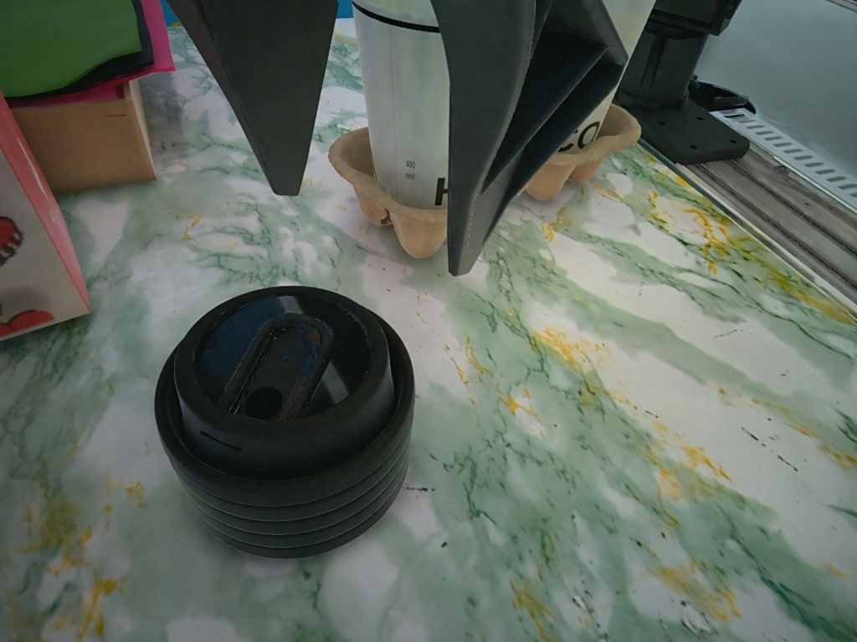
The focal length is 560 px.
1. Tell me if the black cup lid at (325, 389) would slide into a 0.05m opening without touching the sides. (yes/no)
no
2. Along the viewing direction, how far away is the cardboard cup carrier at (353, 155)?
about 0.335m
